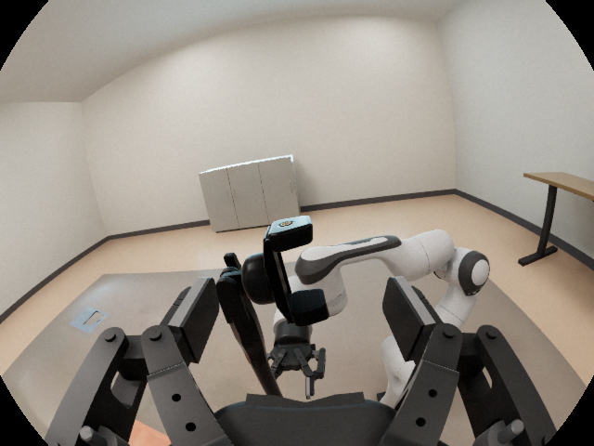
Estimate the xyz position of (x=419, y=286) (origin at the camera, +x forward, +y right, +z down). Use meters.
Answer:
(1.375, 0.840, 0.434)

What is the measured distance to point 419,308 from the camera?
0.254ft

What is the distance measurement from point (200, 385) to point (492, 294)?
182.3 centimetres

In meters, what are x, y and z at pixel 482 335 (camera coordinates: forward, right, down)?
(0.056, 0.066, 0.040)

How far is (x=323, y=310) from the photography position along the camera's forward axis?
16.0 cm

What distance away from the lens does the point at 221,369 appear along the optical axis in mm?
986

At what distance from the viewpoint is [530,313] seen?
797 millimetres

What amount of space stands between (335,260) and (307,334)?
16.7 centimetres

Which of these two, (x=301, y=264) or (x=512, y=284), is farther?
(x=512, y=284)

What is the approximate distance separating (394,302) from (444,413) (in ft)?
0.210

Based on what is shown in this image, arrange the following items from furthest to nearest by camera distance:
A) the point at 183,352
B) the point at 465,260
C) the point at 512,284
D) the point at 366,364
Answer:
the point at 512,284 > the point at 366,364 > the point at 465,260 > the point at 183,352

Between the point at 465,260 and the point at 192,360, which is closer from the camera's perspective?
the point at 192,360

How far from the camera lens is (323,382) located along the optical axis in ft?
2.851

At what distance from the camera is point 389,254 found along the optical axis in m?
0.492

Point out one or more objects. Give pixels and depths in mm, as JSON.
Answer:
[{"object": "black phone stand", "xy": [268, 285], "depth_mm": 151}]

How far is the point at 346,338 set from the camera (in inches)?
43.51

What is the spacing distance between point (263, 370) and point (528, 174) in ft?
6.430

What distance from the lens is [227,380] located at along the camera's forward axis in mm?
917
